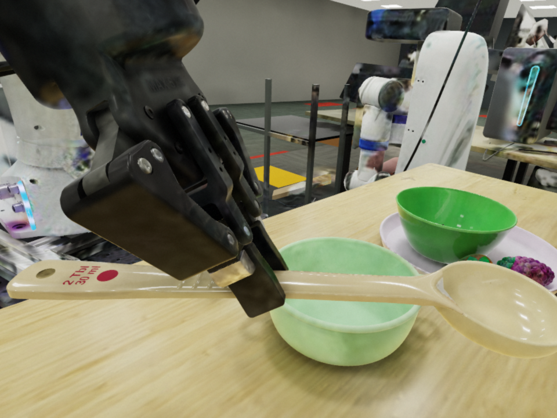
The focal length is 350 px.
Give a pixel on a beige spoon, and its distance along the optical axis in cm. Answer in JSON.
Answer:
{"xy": [486, 304], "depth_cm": 20.0}

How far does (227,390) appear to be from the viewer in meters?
0.284

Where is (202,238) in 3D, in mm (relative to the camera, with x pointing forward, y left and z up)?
(129, 27, -11)

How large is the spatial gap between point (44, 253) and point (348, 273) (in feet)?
1.368

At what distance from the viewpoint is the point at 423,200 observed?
0.540 meters

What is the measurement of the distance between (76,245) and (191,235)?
51.8 cm

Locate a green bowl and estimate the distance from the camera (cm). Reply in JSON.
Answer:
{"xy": [467, 217], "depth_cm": 52.0}

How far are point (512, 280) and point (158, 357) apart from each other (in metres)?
0.283

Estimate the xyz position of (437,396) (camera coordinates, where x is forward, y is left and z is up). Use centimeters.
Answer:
(27.6, -13.0, -15.2)

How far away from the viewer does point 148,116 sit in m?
0.132

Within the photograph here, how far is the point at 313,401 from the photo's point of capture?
0.898 feet

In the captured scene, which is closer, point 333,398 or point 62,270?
point 62,270

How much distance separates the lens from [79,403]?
27.5 centimetres

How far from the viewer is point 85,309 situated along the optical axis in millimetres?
373

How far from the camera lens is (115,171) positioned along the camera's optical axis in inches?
4.21

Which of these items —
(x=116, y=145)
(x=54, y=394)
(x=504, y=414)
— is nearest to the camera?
(x=116, y=145)

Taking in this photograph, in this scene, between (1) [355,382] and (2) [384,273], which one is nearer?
(1) [355,382]

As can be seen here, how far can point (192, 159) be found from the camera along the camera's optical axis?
0.151 m
